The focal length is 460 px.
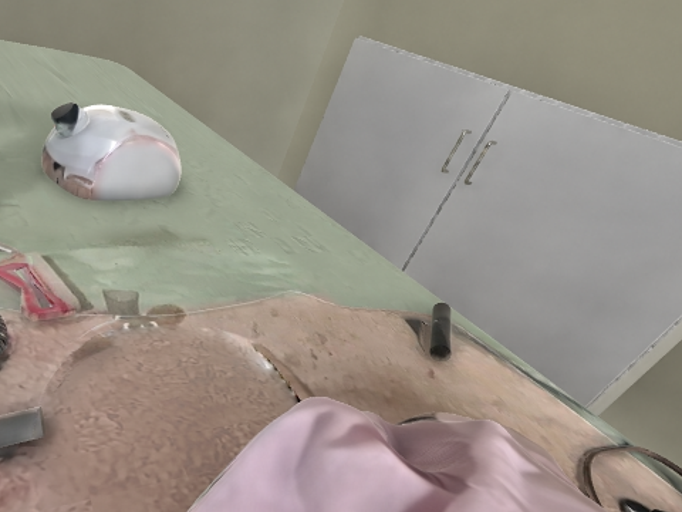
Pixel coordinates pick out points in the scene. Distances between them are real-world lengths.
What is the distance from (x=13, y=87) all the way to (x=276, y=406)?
647mm

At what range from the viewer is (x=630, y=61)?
1736 millimetres

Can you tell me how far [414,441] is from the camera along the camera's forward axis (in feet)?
0.676

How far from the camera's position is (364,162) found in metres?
1.726

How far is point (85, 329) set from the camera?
0.252m

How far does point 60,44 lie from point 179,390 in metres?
1.803

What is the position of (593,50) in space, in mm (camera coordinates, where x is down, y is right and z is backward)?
(-633, 690, -1789)

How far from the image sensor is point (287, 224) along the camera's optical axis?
1.783ft

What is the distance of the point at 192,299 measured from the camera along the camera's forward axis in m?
0.337

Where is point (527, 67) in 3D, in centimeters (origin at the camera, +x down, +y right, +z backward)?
(-64.1, 54.7, -190.0)

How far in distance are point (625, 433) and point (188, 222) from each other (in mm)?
1746

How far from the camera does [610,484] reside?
37.1 centimetres

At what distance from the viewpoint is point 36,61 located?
2.426 ft

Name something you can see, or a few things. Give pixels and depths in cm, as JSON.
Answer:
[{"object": "pink plastic clip", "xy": [34, 310], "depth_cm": 23.7}]
